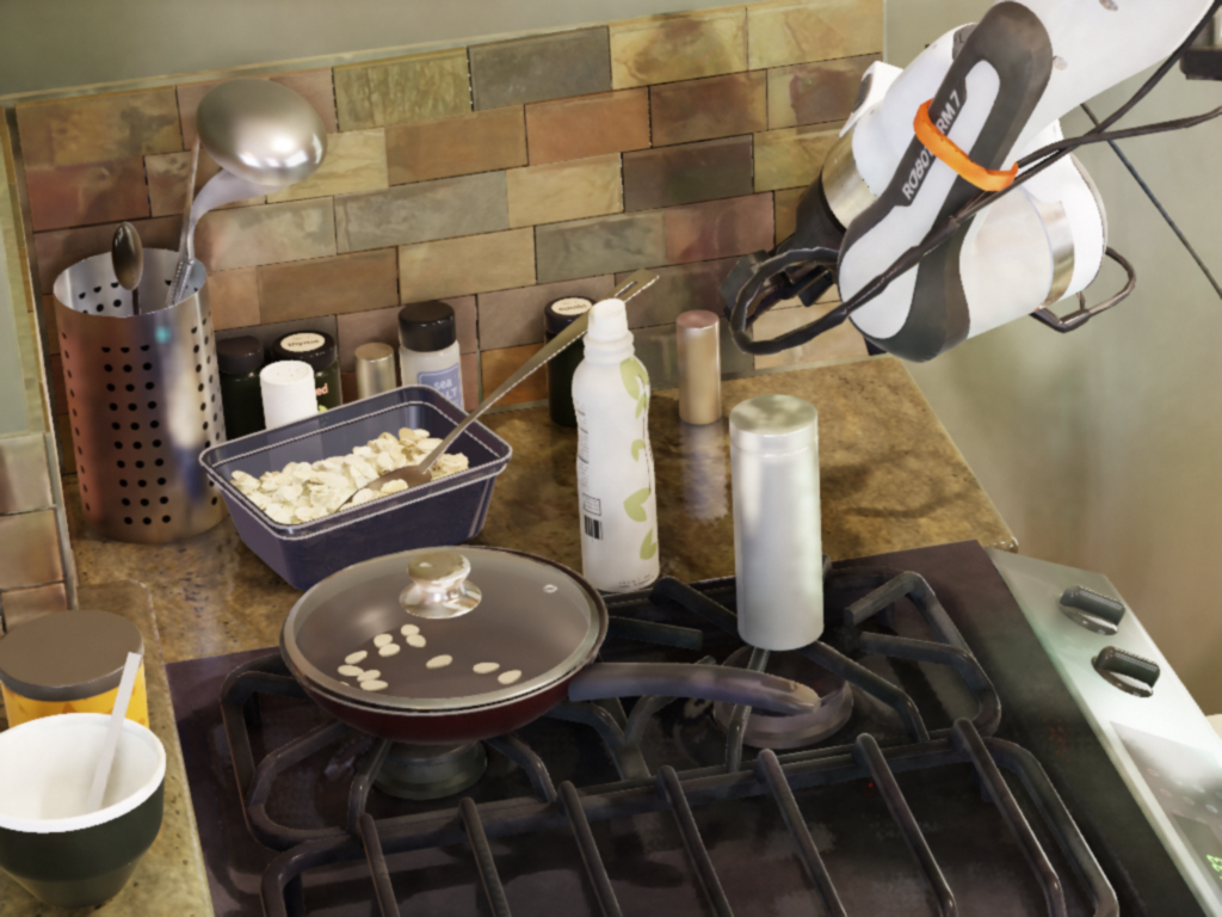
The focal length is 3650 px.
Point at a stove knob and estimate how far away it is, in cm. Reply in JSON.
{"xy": [1118, 669], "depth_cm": 235.8}
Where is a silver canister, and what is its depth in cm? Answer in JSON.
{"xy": [794, 589], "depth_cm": 225.2}
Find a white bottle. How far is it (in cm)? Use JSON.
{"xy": [625, 531], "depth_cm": 243.9}
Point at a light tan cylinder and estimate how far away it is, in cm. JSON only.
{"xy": [698, 361], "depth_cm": 264.8}
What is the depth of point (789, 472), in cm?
221.3
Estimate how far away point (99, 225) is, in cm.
257.2
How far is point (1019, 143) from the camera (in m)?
2.162
